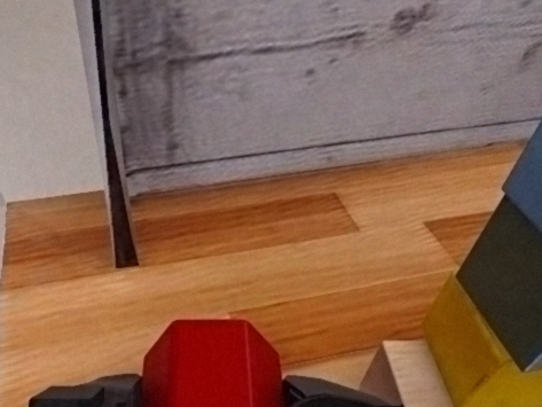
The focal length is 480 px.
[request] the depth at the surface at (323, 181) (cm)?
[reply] 25.9 cm
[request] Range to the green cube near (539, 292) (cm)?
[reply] 10.9 cm
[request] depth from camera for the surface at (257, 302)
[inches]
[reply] 7.6 in
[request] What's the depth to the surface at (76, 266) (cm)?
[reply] 19.4 cm
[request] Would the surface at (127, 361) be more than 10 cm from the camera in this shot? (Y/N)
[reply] Y
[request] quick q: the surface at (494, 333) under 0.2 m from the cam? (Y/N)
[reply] Y
